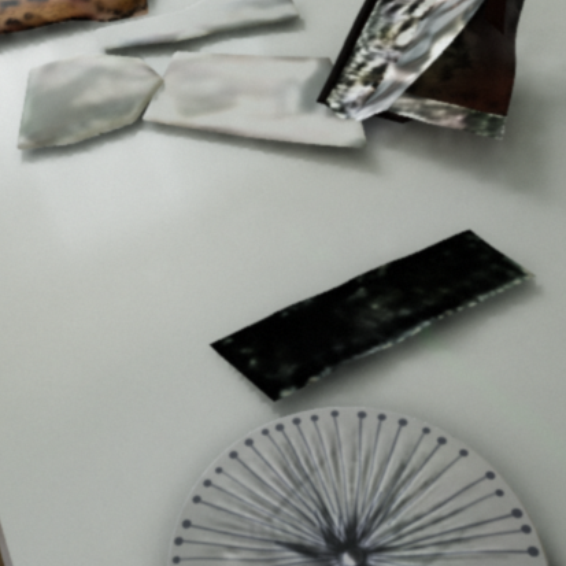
Along its longest axis, the black strip measures 4.3 inches.
